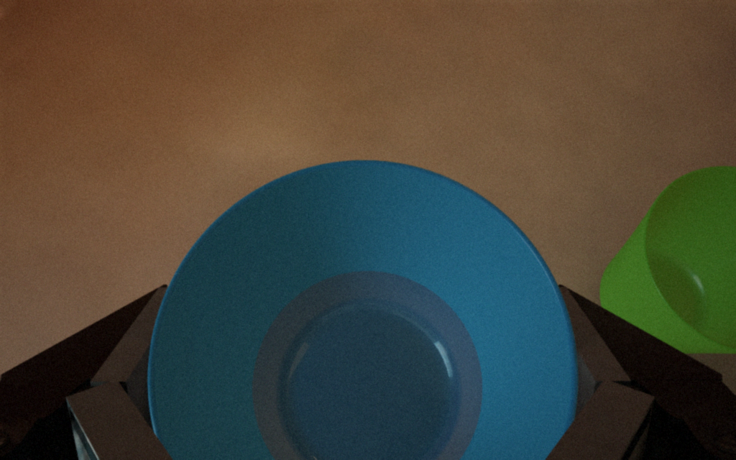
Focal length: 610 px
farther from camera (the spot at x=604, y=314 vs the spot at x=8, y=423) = The spot at x=604, y=314
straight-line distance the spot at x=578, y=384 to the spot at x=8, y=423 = 0.095 meters
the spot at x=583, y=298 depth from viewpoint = 0.132 meters
